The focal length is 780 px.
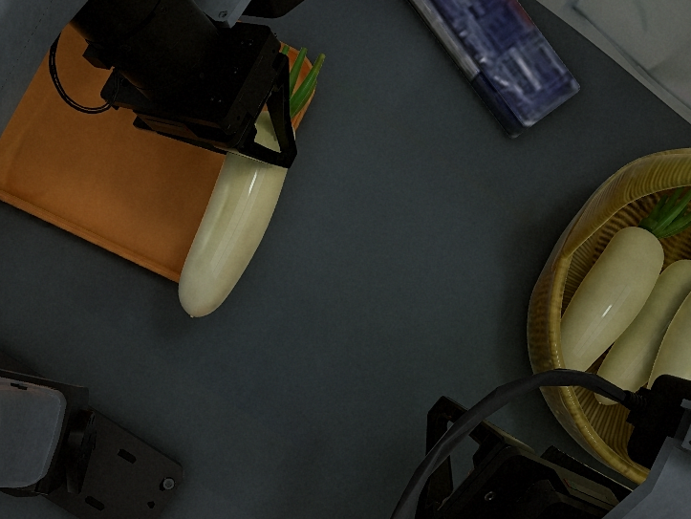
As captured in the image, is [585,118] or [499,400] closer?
[499,400]

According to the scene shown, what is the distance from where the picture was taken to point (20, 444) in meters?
0.39

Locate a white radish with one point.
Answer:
(615,267)

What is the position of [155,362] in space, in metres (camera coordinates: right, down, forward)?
(-0.149, 0.081, 0.614)

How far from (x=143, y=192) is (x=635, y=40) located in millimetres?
456

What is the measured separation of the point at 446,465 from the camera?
0.38 meters

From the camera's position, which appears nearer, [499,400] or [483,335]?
[499,400]

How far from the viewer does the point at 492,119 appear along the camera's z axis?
2.229 feet

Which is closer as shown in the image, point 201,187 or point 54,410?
point 54,410

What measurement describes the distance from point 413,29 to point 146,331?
0.34 meters

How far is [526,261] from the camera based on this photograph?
669 mm

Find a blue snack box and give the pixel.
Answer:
(493, 33)

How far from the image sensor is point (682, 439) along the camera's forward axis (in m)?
0.32

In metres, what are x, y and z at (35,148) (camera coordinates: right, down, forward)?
(-0.242, -0.086, 0.615)

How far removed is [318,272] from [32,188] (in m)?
0.23

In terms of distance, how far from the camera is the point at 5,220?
1.998ft

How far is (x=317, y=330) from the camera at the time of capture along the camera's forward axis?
25.02 inches

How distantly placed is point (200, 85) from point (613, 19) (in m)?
0.44

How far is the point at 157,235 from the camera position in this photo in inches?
24.46
